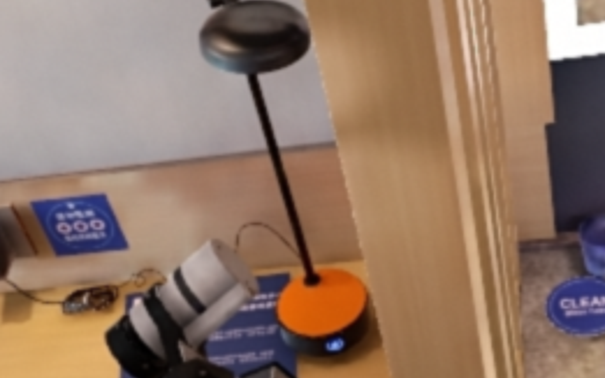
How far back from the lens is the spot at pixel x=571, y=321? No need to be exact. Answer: In this image, the depth of the spot at pixel x=571, y=321 is roughly 129 centimeters.
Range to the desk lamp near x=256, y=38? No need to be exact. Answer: From the lens, the desk lamp near x=256, y=38 is about 103 centimeters away.
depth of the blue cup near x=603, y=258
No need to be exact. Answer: The blue cup near x=603, y=258 is at a depth of 131 centimeters.
